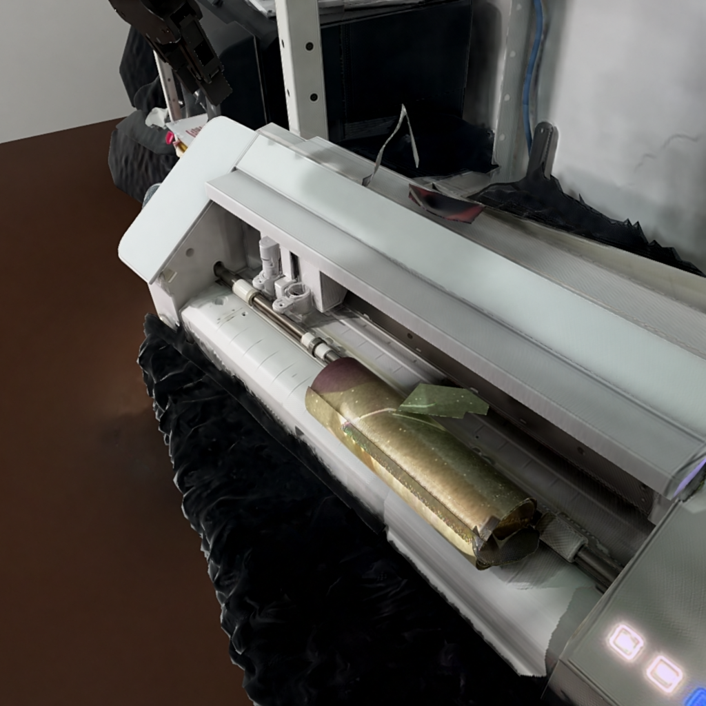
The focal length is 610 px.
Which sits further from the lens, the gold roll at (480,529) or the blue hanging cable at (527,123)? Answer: the blue hanging cable
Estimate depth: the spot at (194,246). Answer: 54.3 centimeters
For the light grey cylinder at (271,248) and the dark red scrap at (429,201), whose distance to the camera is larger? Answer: the light grey cylinder
